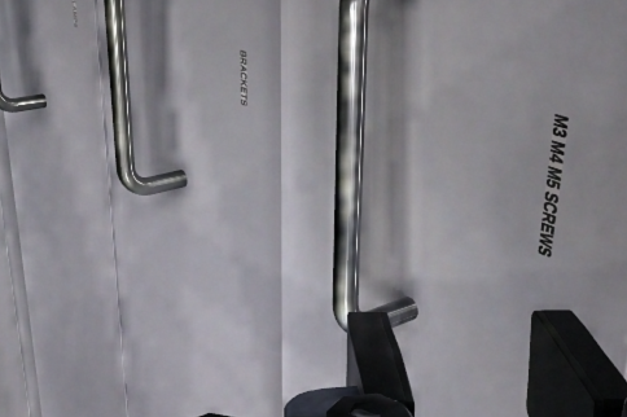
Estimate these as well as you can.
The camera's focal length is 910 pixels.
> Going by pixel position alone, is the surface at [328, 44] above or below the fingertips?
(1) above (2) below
(1)
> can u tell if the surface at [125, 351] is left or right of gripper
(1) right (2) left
(2)
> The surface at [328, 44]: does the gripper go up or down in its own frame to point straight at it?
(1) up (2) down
(1)
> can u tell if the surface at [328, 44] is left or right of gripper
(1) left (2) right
(1)
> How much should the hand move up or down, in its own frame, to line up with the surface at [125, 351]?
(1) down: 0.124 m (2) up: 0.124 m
(1)
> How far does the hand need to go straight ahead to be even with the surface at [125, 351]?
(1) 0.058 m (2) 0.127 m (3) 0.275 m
(3)
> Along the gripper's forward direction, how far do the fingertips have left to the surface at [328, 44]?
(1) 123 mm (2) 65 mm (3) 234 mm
(1)
